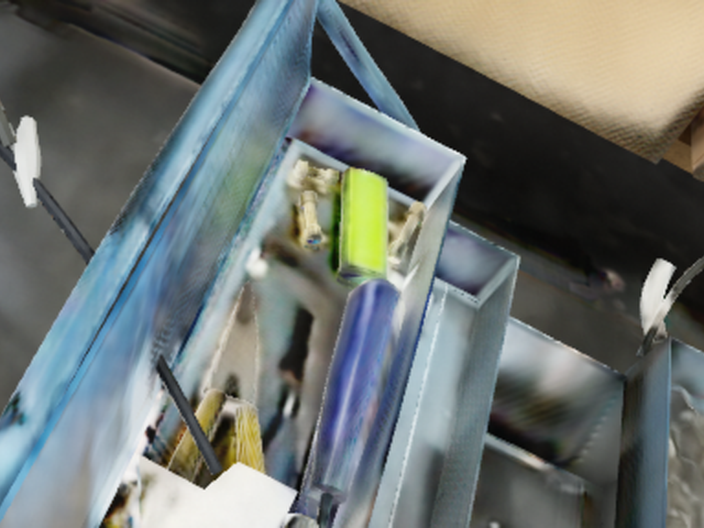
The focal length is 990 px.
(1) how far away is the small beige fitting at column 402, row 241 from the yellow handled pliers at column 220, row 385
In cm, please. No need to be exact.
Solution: 15cm
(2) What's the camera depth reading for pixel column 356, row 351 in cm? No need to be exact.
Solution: 48cm
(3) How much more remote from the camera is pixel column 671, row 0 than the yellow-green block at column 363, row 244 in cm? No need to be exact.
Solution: 11cm
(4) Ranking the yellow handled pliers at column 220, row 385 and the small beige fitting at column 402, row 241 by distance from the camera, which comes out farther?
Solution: the small beige fitting
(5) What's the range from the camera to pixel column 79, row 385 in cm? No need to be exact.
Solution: 29cm
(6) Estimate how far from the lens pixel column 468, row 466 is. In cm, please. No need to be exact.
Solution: 52cm
